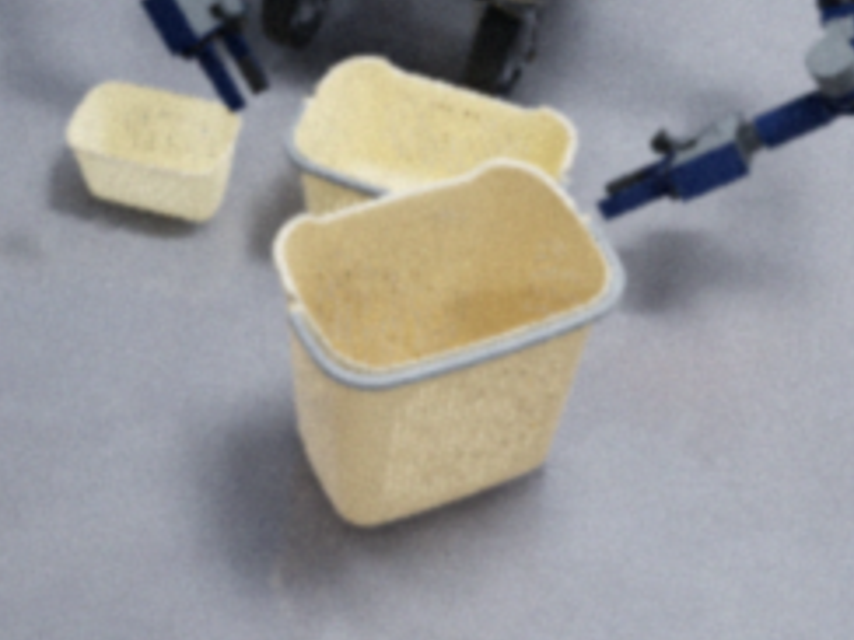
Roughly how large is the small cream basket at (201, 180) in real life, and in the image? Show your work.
Real size ≈ 22.6 cm
Endpoints: (66, 127), (230, 168)
Size in the image = √((230 - 66)² + (168 - 127)²) = 169 px
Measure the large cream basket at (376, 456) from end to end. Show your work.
Real size ≈ 36.4 cm
Endpoints: (294, 382), (622, 288)
Size in the image = √((622 - 294)² + (382 - 288)²) = 341 px
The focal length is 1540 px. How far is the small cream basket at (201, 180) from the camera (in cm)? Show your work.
Distance from the camera = focal length × real size / size in the image = 1540 × 22.6 / 169 = 205.9 cm
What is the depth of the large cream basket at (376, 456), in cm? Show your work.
Distance from the camera = focal length × real size / size in the image = 1540 × 36.4 / 341 = 164.4 cm
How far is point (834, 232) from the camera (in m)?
2.047
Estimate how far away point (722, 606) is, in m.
1.660
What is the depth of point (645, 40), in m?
2.333
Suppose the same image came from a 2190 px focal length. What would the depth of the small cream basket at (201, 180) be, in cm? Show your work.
Distance from the camera = focal length × real size / size in the image = 2190 × 22.6 / 169 = 292.9 cm
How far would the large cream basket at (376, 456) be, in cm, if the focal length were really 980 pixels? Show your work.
Distance from the camera = focal length × real size / size in the image = 980 × 36.4 / 341 = 104.6 cm
